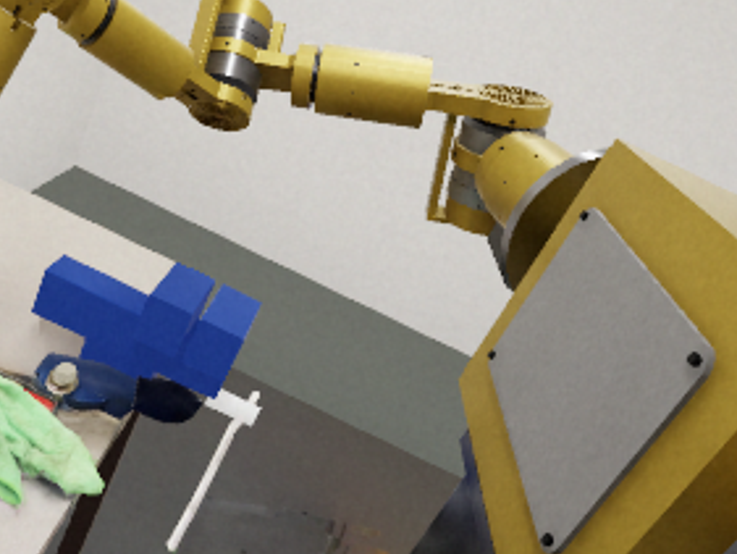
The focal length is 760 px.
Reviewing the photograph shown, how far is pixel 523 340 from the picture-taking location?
60.9cm

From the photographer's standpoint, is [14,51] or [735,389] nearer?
[735,389]

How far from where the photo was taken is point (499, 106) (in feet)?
2.810

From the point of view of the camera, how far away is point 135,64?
0.754 m

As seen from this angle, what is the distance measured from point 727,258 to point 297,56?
562 mm

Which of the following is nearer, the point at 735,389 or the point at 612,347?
the point at 735,389

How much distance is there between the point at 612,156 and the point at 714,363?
0.826ft

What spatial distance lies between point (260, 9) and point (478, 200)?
1.117ft

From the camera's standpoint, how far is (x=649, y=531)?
15.46 inches

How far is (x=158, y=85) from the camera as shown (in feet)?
2.568

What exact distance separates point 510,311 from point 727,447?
0.999 ft

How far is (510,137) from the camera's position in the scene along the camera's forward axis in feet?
2.797

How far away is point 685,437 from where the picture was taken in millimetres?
397

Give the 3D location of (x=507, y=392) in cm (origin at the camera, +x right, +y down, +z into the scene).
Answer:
(10.4, 8.8, 59.5)

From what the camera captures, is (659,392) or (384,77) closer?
(659,392)

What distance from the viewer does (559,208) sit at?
707mm

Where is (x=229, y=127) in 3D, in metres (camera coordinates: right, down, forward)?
(-0.166, -0.178, 0.889)
